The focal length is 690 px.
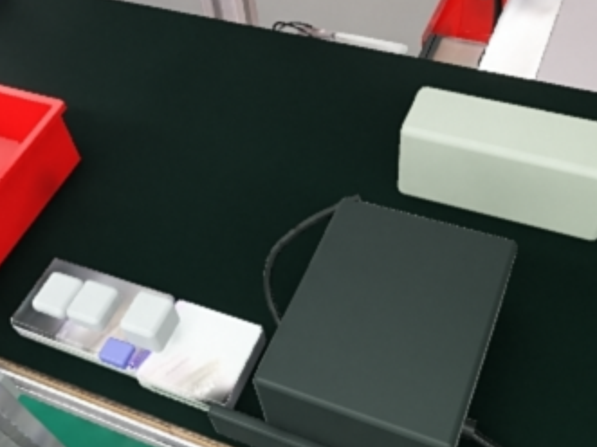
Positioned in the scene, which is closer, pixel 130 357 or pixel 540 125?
pixel 130 357

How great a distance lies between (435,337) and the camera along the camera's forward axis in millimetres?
360

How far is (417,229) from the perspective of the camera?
406mm

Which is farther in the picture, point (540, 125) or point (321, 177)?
point (321, 177)

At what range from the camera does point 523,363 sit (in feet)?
1.438

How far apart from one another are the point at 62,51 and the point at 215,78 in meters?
0.162

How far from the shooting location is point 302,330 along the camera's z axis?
37.0 cm

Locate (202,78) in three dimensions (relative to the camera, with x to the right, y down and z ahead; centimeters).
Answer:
(-8.6, -12.8, 64.1)

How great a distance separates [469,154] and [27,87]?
414 mm

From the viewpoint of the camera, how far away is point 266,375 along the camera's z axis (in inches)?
13.96

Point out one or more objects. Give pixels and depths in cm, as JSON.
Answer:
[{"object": "dark grey box", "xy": [367, 354], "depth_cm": 35.8}]

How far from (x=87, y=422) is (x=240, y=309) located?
22.90 inches

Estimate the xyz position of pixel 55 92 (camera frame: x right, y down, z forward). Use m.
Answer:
(-0.222, -0.117, 0.647)

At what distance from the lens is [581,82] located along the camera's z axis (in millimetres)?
729

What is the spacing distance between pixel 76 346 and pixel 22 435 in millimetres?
126

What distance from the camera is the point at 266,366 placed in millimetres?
358

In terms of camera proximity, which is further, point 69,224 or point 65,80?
point 65,80

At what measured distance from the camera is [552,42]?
771 millimetres
